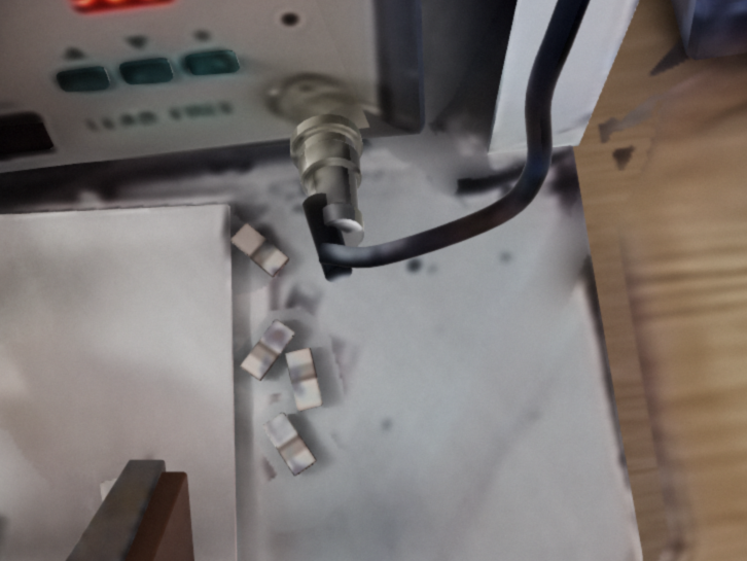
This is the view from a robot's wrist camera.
Centering the claw on the surface at (506, 19) means moving it 0.4 in right and 1.1 in up.
Checking the surface at (413, 460) against the surface at (740, 41), the one nearer my gripper is the surface at (413, 460).
To grasp the stray connector at pixel (293, 450), the jaws have to slide left.
In the pointing direction, the distance still to close between the jaws and the surface at (506, 19) is 7.9 in.
Along where the gripper points, the separation between its tips and the stray connector at pixel (293, 450) is 5.0 in.
